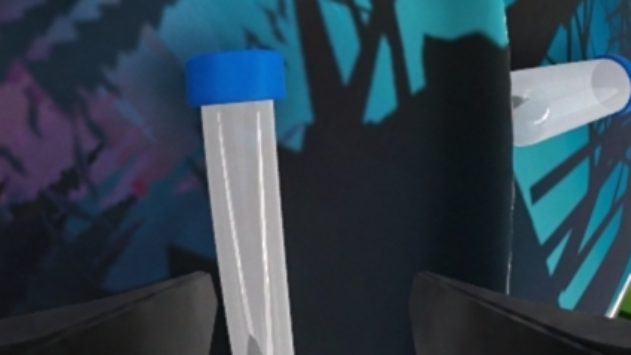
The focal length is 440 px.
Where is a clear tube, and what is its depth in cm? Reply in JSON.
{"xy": [254, 312], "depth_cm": 10.2}
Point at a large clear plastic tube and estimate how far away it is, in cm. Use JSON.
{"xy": [552, 93], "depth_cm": 13.4}
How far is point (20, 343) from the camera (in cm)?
3.3
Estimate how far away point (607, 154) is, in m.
0.221
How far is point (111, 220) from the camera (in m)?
0.096
